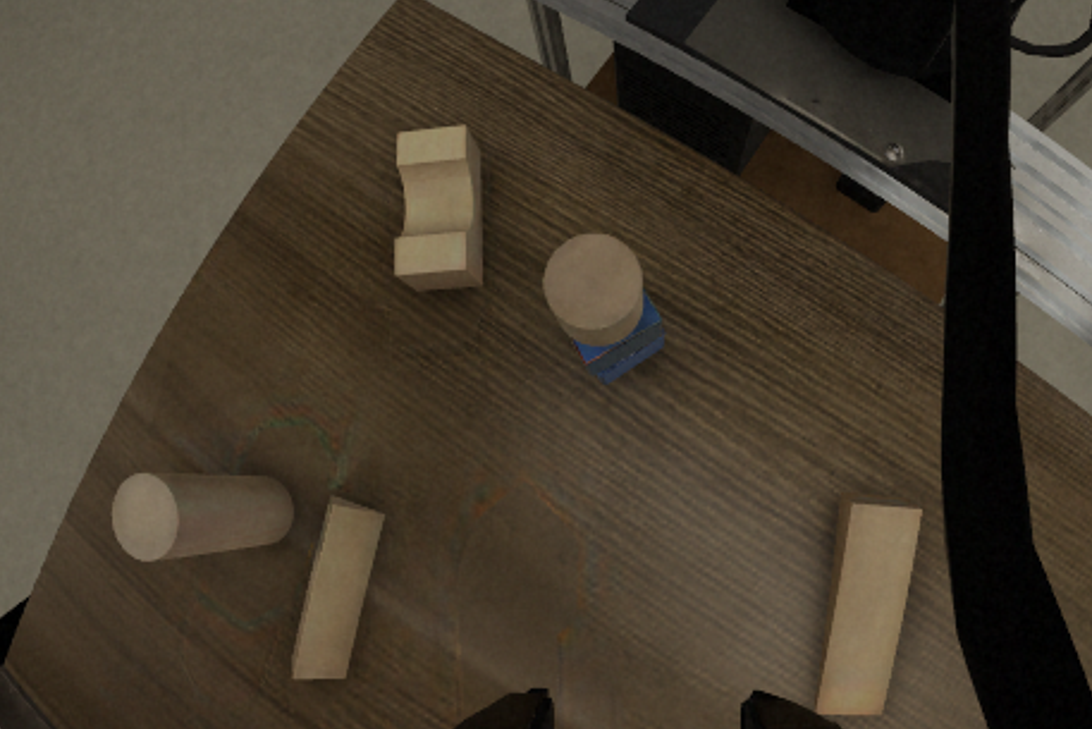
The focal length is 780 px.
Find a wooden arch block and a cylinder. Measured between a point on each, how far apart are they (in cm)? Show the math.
Wooden arch block: pixel (443, 158), depth ≈ 29.3 cm
Cylinder: pixel (593, 285), depth ≈ 22.7 cm
Gap in the image plane ≈ 8.9 cm
Depth gap = 29.3 − 22.7 = 6.6 cm
Distance = √(gap in the image plane² + depth gap²) = √(8.9² + 6.6²) = 11.1 cm
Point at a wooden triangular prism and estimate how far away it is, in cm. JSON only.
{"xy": [335, 596], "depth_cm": 28.9}
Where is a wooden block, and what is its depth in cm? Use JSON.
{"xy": [866, 572], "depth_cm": 28.9}
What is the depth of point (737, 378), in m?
0.314
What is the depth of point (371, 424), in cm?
31.1
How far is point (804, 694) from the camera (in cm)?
29.9
